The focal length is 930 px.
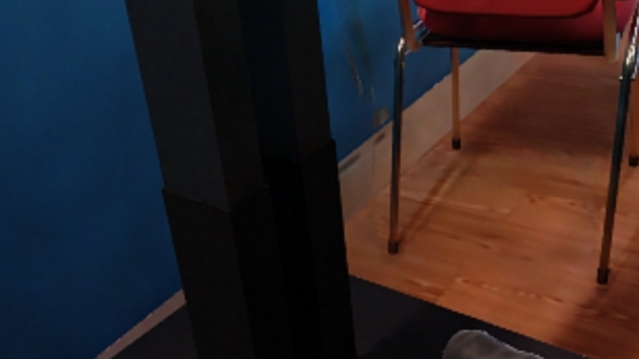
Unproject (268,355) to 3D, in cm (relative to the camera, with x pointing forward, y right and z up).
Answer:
(84.3, -4.7, -16.2)

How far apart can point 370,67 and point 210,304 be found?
3.556ft

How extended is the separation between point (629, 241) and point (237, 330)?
43.31 inches

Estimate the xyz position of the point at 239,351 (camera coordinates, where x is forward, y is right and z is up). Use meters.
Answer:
(0.838, -0.073, -0.157)

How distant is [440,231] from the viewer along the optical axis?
180.6cm

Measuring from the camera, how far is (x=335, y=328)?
924 millimetres

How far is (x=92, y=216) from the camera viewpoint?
1.29 meters

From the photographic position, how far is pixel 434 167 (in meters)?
2.04

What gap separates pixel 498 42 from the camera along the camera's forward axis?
1.61m

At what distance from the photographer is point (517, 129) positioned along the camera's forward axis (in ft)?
7.09

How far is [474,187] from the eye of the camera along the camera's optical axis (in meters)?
1.94

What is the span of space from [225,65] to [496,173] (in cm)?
135.3

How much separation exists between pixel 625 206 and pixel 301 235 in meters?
1.15

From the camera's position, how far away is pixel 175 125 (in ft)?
2.47

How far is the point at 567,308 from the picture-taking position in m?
1.55

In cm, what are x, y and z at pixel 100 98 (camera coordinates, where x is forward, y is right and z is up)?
(126.2, -29.5, 10.8)

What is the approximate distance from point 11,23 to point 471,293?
892mm
